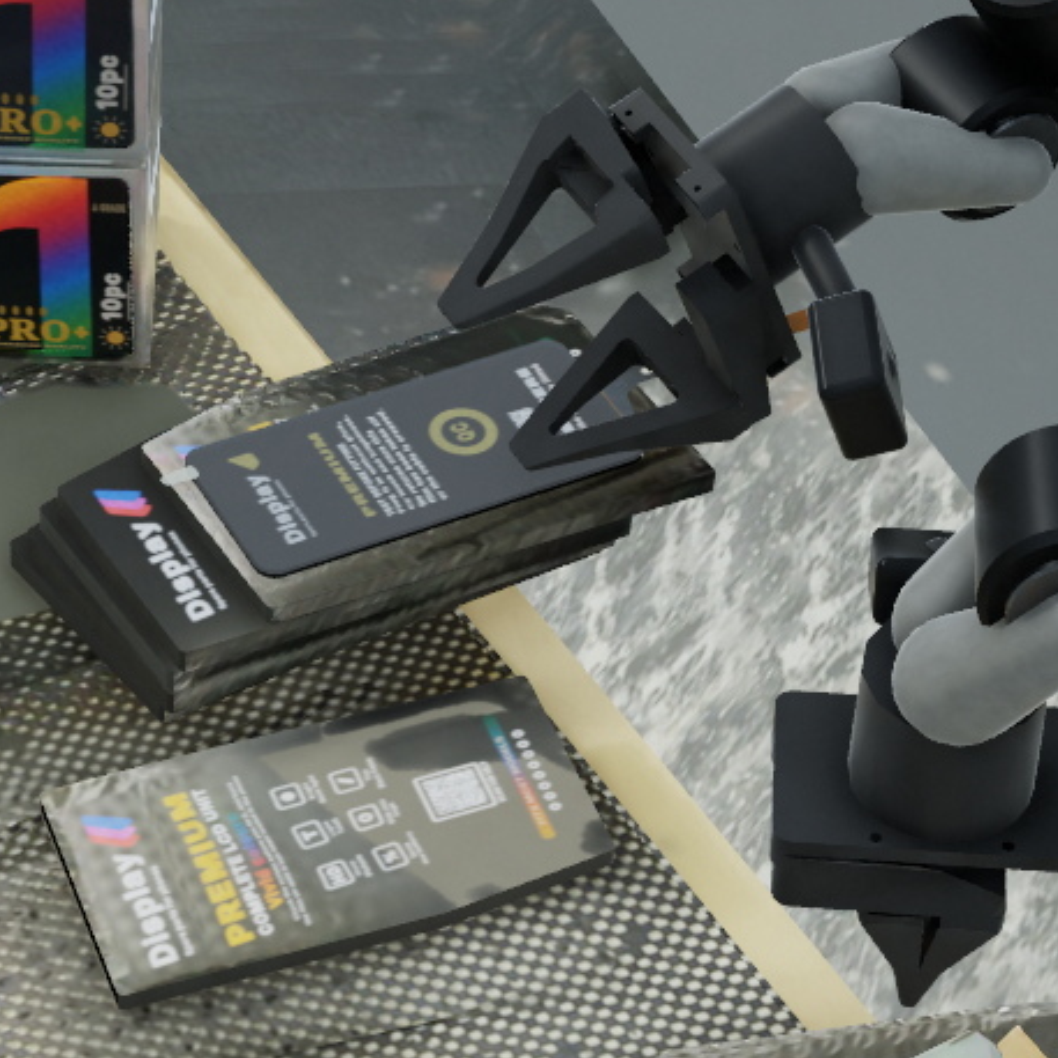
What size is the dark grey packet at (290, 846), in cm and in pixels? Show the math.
True size ≈ 18.7 cm
Edges: (76, 902), (578, 773)
Size in the image = sqrt((578 - 76)^2 + (902 - 773)^2) = 518 px
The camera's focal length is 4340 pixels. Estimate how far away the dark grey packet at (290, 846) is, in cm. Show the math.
Depth = focal length * true size / size in the image = 4340 * 18.7 / 518 = 156.7 cm
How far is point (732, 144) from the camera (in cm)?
149.4
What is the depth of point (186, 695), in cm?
154.5
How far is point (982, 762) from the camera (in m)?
1.29
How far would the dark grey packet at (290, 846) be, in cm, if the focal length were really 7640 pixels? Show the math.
Depth = focal length * true size / size in the image = 7640 * 18.7 / 518 = 275.8 cm
